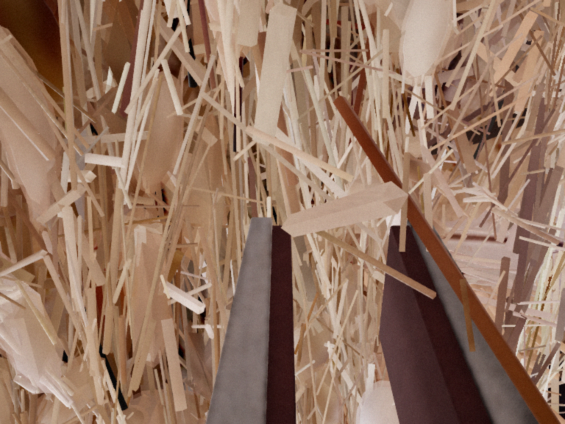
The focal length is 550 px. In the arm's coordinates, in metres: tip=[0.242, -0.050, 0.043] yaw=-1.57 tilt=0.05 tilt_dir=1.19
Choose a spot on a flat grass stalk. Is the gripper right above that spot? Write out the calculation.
Flat grass stalk: at (141, 361)
Going straight down, the gripper lands at: (329, 168)
Error right in the picture ≈ -0.048 m
Error up in the picture ≈ -0.047 m
Picture right, in the arm's axes = (cos(yaw), sin(yaw)) = (cos(-1.57), sin(-1.57)) = (0.001, -1.000)
Picture up, in the arm's axes = (-sin(yaw), cos(yaw)) = (1.000, 0.001)
Move = error right × picture right + error up × picture up = -0.048 × (0.001, -1.000) + (-0.047) × (1.000, 0.001) = (-0.047, 0.048) m
Goal = tip + move = (0.242, -0.050) + (-0.047, 0.048) = (0.195, -0.002) m
Distance to move = √((-0.047)² + 0.048²) = 0.067 m
Lined up (within 0.02 m)? 0.067 ≥ 0.02, so no
